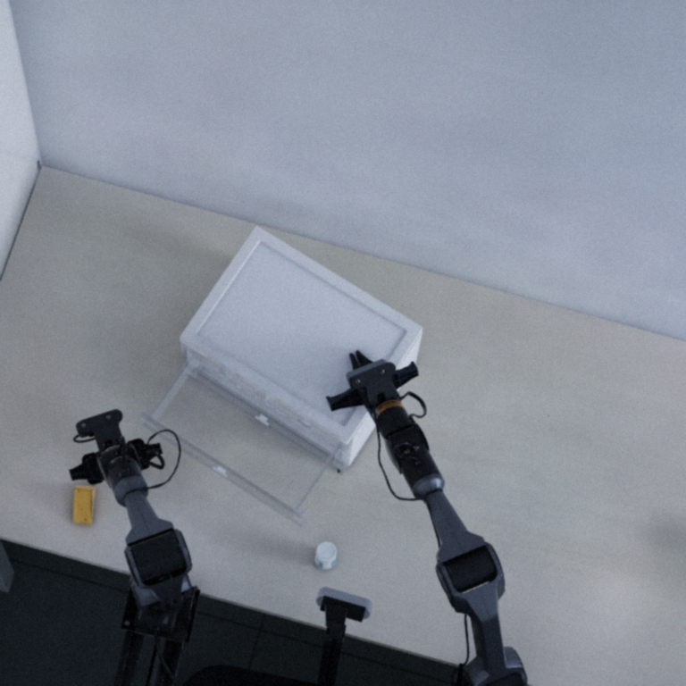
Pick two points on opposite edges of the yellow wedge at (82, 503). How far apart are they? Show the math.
Real size ≈ 6.8 cm
Endpoints: (81, 523), (84, 486)
Size in the image = sqrt((84 - 81)^2 + (523 - 486)^2) = 37 px
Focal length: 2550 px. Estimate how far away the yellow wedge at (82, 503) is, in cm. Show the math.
Depth = focal length * real size / size in the image = 2550 * 6.8 / 37 = 468.6 cm
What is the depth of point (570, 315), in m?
4.711
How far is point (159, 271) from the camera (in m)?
4.709
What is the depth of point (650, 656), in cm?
453.1
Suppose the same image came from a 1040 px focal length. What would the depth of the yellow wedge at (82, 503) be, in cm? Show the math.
Depth = focal length * real size / size in the image = 1040 * 6.8 / 37 = 191.1 cm
